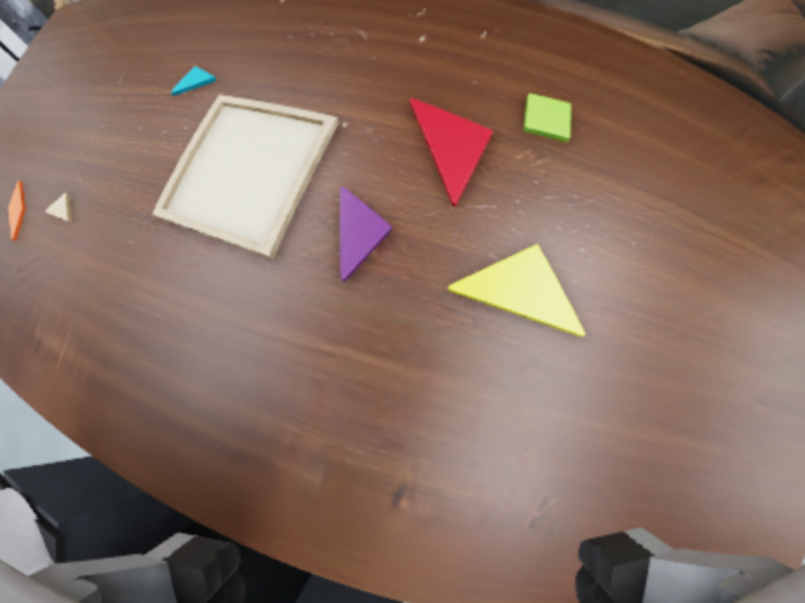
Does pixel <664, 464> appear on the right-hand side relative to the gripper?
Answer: Yes.
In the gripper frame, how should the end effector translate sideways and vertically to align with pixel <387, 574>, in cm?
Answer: In the gripper frame, pointing the fingers straight at pixel <387, 574> calls for a shift of 2.4 cm left and 14.8 cm down.
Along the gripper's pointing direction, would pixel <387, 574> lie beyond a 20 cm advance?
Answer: Yes.
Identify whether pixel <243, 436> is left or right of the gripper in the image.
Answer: Left, I think.
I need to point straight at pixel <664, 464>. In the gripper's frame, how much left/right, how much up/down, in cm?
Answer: In the gripper's own frame, pointing the fingers straight at pixel <664, 464> calls for a shift of 24.3 cm right and 6.0 cm down.
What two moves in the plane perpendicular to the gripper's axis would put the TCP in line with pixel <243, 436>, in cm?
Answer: It's 15.5 cm left and 2.4 cm down in the gripper's frame.
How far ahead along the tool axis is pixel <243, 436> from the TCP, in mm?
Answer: About 264 mm.
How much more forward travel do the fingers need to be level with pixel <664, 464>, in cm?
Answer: Roughly 25.6 cm ahead of the tips.
